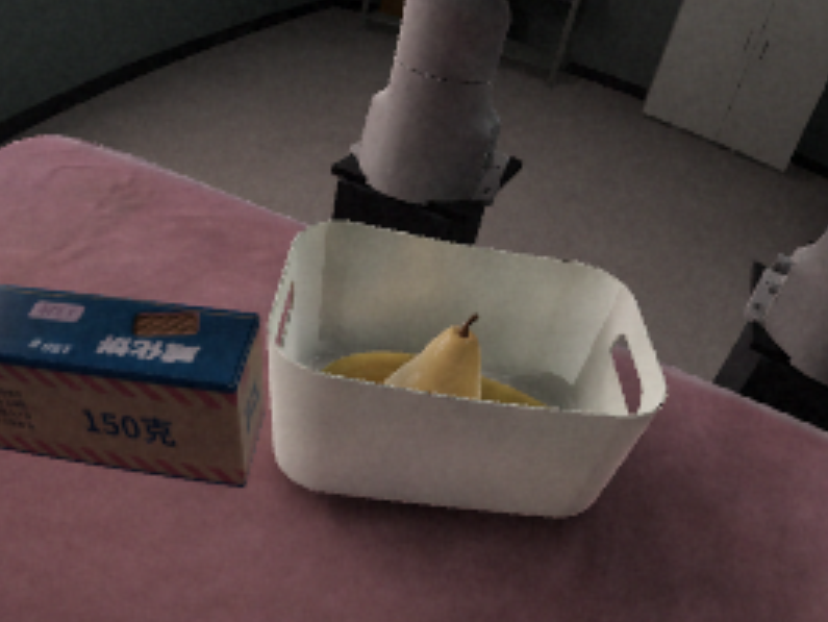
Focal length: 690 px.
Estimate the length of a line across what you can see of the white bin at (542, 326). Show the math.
True span ≈ 25.1 cm
Edges: (269, 348), (664, 398)
Apparent span = √((664 − 269)² + (398 − 348)²) = 398 px
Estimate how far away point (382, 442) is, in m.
0.380
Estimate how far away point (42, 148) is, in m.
0.637
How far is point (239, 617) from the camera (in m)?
0.344
